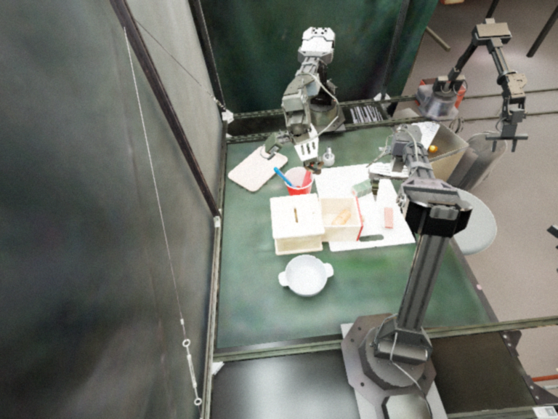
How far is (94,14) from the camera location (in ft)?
1.377

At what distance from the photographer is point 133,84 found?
1.696 feet

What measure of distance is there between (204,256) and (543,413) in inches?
34.84

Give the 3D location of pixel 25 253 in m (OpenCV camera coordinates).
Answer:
(-0.248, 0.043, 0.269)

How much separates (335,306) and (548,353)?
132.0 centimetres

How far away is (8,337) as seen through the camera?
0.800 ft

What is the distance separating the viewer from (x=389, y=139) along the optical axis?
3.813 feet

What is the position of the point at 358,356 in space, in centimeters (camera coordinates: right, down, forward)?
(19.3, 35.7, 66.5)

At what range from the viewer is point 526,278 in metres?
1.529

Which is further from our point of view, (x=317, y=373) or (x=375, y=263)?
(x=375, y=263)

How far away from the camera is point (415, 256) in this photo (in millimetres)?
484

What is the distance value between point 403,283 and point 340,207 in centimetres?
29.5

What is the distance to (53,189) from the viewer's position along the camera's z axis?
0.309 metres

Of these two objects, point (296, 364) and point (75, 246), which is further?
point (296, 364)

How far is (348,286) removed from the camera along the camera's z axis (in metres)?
0.798

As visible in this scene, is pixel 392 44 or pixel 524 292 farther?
pixel 524 292

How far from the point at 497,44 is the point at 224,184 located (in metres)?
1.002

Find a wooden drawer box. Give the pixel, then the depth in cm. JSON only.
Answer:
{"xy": [291, 223], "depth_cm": 81.1}
